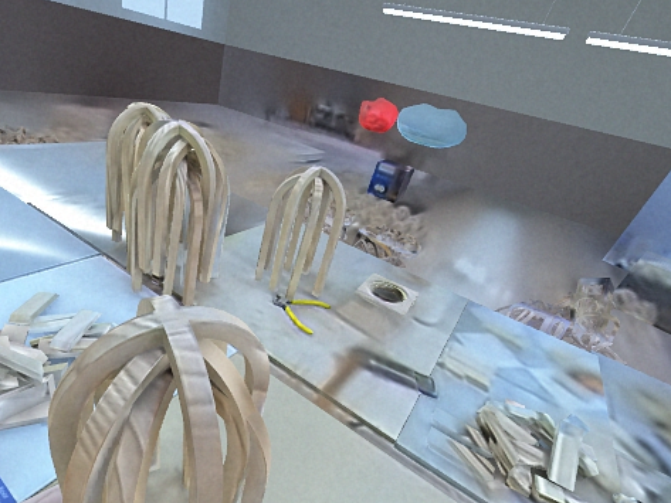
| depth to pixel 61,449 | 0.189 metres |
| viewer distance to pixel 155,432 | 0.187 metres |
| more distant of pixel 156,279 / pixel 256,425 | pixel 156,279 |
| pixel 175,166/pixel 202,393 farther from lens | pixel 175,166 |
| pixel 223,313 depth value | 0.241 metres |
